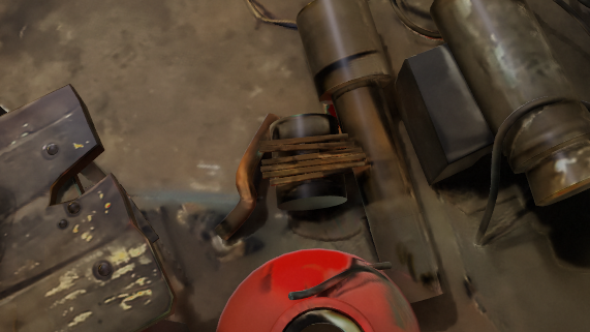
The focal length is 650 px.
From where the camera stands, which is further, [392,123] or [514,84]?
[392,123]

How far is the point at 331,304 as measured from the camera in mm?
919

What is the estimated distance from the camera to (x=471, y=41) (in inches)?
45.46

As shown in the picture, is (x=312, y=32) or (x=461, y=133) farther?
(x=312, y=32)

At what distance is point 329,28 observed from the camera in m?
1.231

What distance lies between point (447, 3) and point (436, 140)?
0.251 m

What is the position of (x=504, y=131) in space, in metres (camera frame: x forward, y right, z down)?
(1.091, 0.353, -0.057)

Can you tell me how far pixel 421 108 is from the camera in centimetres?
120.9

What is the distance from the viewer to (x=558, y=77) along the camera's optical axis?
1.107m

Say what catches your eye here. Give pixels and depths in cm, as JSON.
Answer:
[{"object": "dark block", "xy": [442, 122], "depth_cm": 117.9}, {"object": "short cylinder", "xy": [301, 191], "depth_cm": 117.1}, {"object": "worn metal cylinder", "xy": [497, 76], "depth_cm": 112.5}, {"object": "bent brown rod", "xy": [244, 188], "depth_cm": 122.3}]

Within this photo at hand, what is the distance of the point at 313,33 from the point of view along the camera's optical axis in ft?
4.097

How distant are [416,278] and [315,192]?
0.778 feet

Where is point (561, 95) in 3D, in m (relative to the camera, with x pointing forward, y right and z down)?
(1.092, 0.449, -0.118)

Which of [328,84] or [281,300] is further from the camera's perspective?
[328,84]

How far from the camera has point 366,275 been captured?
1.012 metres

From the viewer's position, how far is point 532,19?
1152mm

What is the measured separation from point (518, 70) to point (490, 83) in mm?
51

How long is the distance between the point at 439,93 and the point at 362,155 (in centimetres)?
18.3
